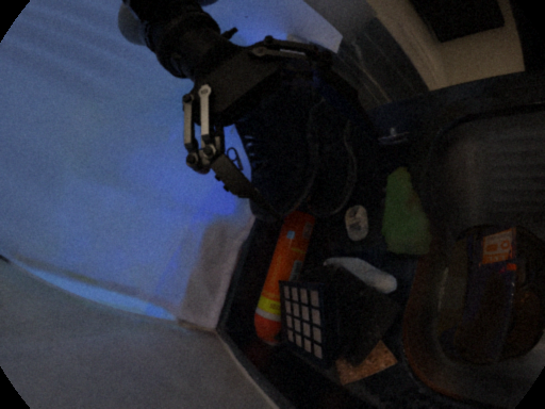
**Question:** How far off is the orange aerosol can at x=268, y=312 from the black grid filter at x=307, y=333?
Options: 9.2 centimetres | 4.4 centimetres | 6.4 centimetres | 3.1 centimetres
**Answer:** 9.2 centimetres

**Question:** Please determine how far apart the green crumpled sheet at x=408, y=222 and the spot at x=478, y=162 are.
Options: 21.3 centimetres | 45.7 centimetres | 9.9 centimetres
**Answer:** 21.3 centimetres

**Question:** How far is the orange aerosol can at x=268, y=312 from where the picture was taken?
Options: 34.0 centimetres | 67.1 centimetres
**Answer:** 34.0 centimetres

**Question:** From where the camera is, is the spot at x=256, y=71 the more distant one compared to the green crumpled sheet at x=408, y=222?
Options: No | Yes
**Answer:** No

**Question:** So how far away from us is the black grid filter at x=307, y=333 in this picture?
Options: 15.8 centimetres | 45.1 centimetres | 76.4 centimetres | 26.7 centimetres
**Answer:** 26.7 centimetres

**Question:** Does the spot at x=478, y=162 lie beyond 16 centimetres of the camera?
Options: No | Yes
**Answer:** Yes

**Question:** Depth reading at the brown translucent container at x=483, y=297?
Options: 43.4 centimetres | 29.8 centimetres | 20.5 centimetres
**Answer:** 20.5 centimetres

